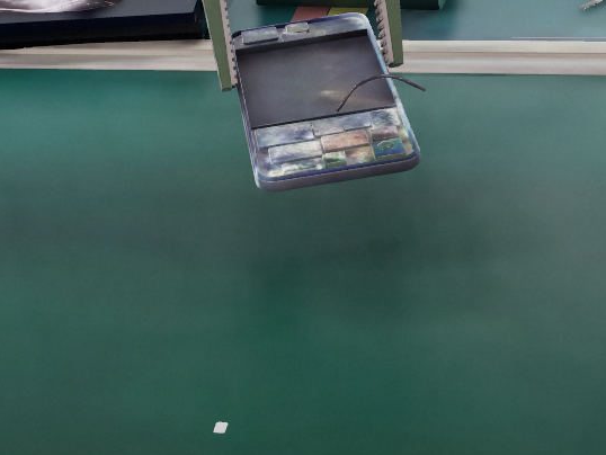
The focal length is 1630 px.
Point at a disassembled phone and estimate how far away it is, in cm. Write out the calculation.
Pixel: (293, 98)
Edges: (242, 113), (418, 85)
Size in pixels = sqrt((418 - 242)^2 + (113 - 85)^2) = 178 px
True size: about 8.5 cm
Depth = focal length * true size / size in pixels = 1630 * 8.5 / 178 = 77.8 cm
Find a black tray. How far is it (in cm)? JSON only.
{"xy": [148, 14], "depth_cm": 100.6}
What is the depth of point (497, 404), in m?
0.69
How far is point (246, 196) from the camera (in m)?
0.85
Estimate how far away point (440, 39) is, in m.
0.98
